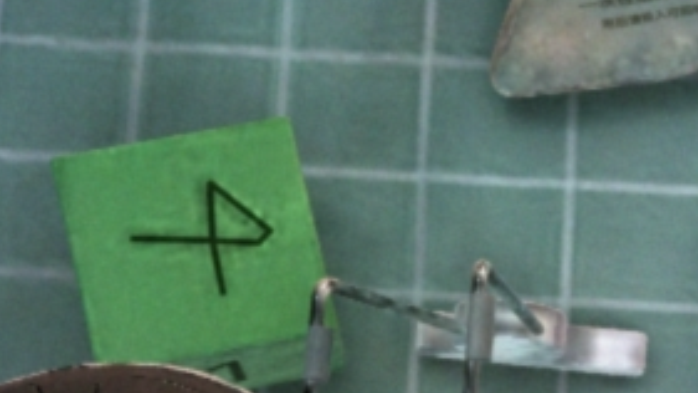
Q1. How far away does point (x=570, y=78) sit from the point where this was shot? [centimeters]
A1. 81

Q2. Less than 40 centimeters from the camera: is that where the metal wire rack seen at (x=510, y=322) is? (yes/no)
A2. No.

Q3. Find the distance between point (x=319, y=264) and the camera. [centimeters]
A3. 75

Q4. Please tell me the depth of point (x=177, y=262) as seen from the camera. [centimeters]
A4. 75

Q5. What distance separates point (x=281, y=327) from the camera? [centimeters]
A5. 75

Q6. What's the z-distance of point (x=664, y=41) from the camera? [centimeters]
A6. 81

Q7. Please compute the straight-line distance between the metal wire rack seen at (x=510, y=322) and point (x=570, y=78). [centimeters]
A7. 9

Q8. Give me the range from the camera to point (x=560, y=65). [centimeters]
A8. 81

